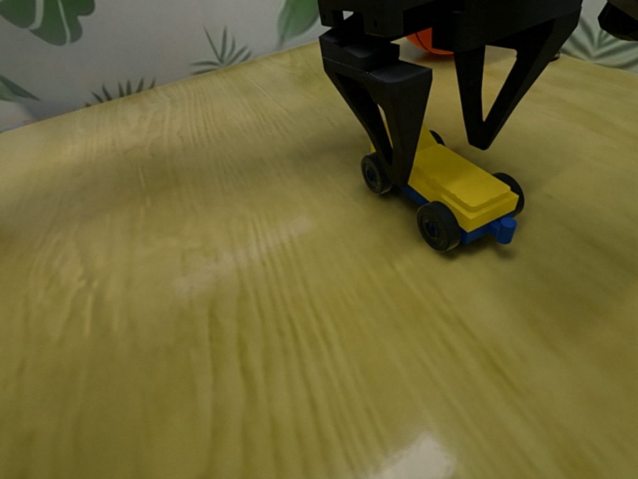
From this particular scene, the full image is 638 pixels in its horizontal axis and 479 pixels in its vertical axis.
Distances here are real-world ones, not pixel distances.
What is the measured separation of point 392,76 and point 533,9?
6.9 cm

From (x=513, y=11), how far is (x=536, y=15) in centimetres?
1.3

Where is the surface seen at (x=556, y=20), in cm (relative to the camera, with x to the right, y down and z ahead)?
(10.6, -9.7, 15.6)

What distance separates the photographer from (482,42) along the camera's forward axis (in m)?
0.146

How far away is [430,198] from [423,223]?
1.5 centimetres

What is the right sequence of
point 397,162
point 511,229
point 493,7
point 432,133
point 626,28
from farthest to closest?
point 432,133
point 397,162
point 511,229
point 493,7
point 626,28

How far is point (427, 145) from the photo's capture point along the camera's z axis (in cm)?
22.0

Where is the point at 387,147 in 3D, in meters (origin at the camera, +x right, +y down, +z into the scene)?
(0.039, -0.053, 0.203)

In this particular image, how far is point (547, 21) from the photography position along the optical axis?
158mm

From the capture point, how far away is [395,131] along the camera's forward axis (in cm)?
16.7

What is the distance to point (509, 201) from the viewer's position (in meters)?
0.178

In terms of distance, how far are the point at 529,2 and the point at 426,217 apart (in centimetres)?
10.3

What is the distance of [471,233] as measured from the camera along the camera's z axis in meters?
0.180

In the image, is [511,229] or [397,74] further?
[511,229]

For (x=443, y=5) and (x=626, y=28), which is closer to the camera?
(x=626, y=28)

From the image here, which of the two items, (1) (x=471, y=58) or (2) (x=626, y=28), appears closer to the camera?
(2) (x=626, y=28)

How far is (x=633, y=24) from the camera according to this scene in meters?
0.099

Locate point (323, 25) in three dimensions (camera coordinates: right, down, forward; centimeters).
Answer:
(0.2, -10.5, 17.2)

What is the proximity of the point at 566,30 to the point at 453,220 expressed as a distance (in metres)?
0.100

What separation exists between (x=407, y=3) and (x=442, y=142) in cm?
11.8

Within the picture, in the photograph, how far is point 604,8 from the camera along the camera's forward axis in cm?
10.6

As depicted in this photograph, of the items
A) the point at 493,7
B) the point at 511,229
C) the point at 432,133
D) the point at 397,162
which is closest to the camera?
the point at 493,7

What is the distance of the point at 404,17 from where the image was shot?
17.5 centimetres
